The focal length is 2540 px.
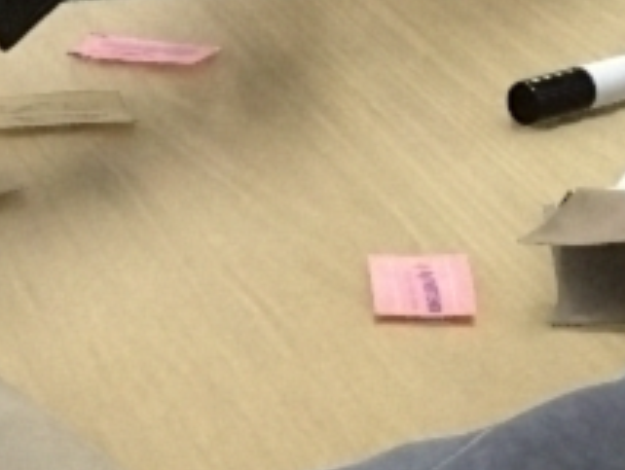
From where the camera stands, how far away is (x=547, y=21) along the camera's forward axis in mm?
1196

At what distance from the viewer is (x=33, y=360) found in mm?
795

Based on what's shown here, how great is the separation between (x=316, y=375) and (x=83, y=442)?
88 mm

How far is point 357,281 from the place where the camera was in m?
0.86

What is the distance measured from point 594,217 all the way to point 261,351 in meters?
0.12

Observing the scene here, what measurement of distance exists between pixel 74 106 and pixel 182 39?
0.13 metres

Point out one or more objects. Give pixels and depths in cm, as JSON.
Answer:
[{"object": "brown sugar packet", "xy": [103, 112], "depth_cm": 103.9}, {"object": "pink sweetener packet", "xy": [442, 296], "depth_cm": 84.3}]

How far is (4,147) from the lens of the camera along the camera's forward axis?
3.285 feet

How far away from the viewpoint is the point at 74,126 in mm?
1028

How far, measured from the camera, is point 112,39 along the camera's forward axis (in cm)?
114.3

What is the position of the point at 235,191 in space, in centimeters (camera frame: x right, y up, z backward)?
(-2.9, 1.6, -95.4)

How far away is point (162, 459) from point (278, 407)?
5.1 cm

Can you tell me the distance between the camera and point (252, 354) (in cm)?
80.2

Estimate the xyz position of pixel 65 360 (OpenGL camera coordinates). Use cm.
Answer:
(-7.7, -3.9, -79.5)

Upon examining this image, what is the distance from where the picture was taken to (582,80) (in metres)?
1.04
